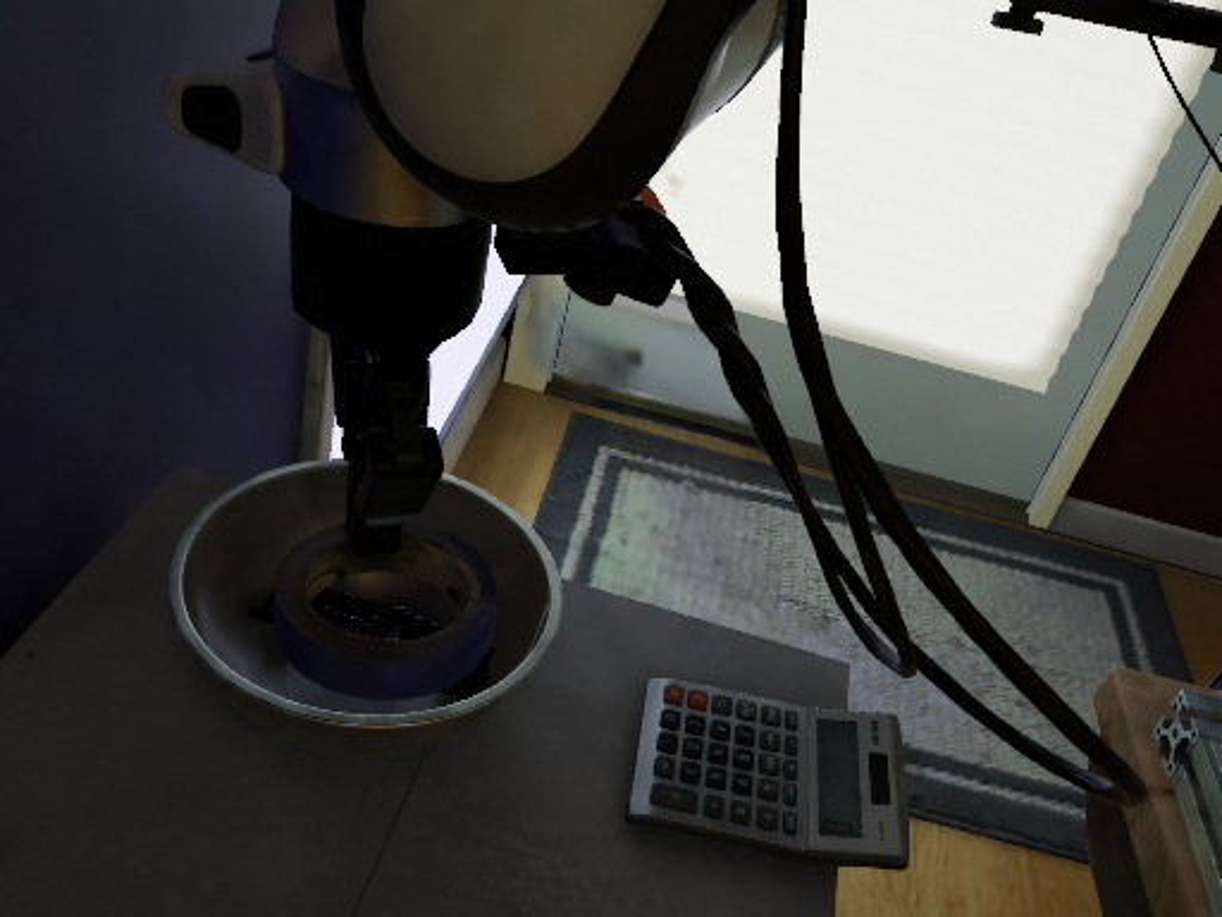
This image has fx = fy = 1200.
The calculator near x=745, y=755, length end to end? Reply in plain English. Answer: Around 14.4 centimetres, longest side.
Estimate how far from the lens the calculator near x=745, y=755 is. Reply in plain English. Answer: Approximately 64.9 centimetres.
